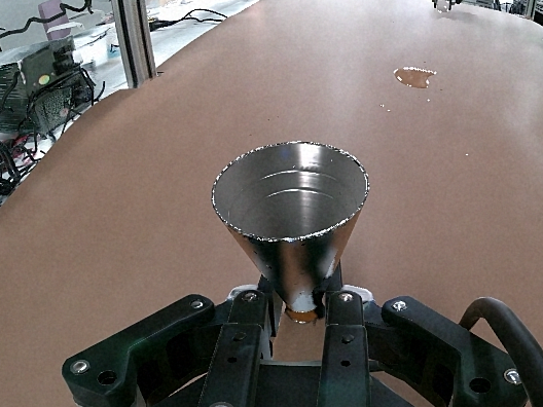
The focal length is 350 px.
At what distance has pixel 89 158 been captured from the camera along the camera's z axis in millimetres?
367

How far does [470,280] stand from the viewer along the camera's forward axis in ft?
0.696

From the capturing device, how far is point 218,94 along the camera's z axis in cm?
46.9

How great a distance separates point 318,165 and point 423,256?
6.13 inches

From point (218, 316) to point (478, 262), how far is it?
20.0 centimetres

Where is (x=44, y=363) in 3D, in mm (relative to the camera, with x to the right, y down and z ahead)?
(-158, 108, 186)

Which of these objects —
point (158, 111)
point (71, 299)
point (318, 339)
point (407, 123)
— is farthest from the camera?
point (158, 111)

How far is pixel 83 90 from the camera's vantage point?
0.473m

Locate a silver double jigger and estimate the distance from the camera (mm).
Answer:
[296,231], 135 mm

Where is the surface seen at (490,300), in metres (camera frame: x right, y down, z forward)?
(0.053, 0.025, 0.071)

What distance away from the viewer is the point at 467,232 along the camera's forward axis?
24.5 cm

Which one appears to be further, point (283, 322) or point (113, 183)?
point (113, 183)

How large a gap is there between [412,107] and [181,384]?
0.414 meters

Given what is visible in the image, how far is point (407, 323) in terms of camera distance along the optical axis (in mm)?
98

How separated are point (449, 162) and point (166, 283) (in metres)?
0.284

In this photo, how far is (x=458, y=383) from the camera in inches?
2.73

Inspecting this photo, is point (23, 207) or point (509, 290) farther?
point (23, 207)

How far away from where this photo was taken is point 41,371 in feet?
0.595
